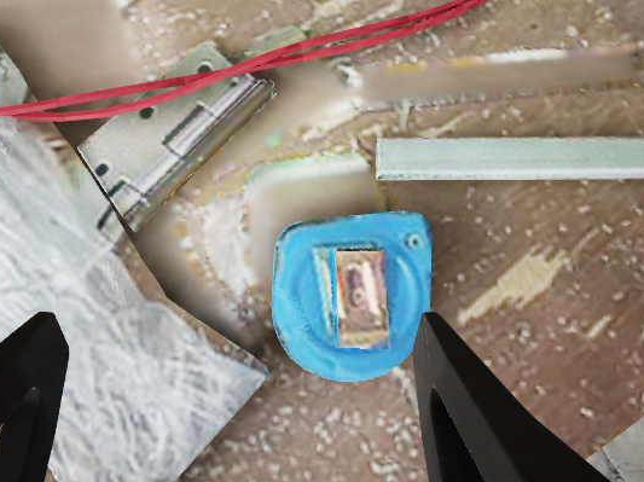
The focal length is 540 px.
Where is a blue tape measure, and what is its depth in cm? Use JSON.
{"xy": [353, 284], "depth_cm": 17.1}
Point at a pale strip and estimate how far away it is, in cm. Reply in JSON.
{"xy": [643, 164], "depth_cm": 20.0}
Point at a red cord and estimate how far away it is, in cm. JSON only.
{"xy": [453, 10], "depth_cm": 21.0}
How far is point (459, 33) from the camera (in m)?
0.22
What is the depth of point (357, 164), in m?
0.21
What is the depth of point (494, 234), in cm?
20.1
